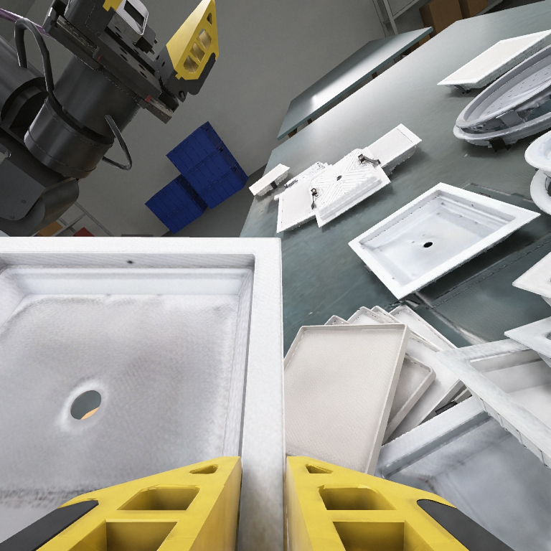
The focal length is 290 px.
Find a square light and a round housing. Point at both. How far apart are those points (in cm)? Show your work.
Square light: pixel (355, 180), depth ≈ 52.5 cm
Round housing: pixel (517, 86), depth ≈ 44.3 cm
Gap across the image ≈ 25.5 cm
Depth gap = 52.5 - 44.3 = 8.2 cm
Straight-line distance = sqrt(gap across the image^2 + depth gap^2) = sqrt(25.5^2 + 8.2^2) = 26.8 cm
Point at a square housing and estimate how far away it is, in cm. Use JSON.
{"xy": [471, 215], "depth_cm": 33.6}
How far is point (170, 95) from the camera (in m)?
0.272
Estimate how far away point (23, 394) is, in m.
0.110
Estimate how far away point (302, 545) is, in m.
0.045
